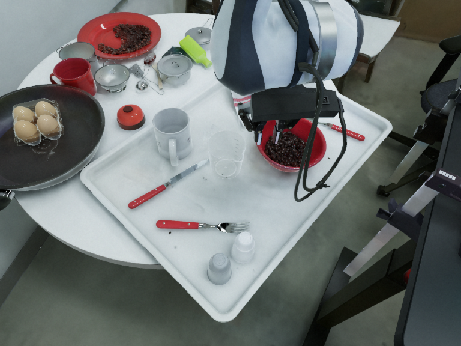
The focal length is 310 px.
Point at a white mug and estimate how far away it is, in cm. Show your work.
Pixel: (177, 130)
Edge pixels: (168, 107), (179, 160)
Size in the image = sqrt((179 - 168)^2 + (160 - 107)^2) = 54 px
True size: about 12.3 cm
Distance from the camera = focal length * true size / size in the image = 310 * 12.3 / 54 = 70.6 cm
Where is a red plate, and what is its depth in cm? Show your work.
Pixel: (96, 27)
Edge pixels: (77, 36), (161, 36)
Size in the image = 161 - 77 = 84 px
True size: about 25.9 cm
Distance from the camera = focal length * true size / size in the image = 310 * 25.9 / 84 = 95.6 cm
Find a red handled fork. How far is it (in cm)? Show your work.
Pixel: (222, 229)
Edge pixels: (156, 225), (235, 227)
Size in the image = sqrt((235 - 156)^2 + (227 - 225)^2) = 79 px
True size: about 16.0 cm
Distance from the camera = focal length * true size / size in the image = 310 * 16.0 / 79 = 62.8 cm
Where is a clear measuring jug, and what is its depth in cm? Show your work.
Pixel: (226, 154)
Edge pixels: (221, 130), (234, 177)
Size in the image = sqrt((234 - 221)^2 + (177 - 130)^2) = 49 px
True size: about 10.8 cm
Distance from the camera = focal length * true size / size in the image = 310 * 10.8 / 49 = 68.3 cm
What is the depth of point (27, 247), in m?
1.259
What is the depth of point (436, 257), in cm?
35.2
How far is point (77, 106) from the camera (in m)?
0.805
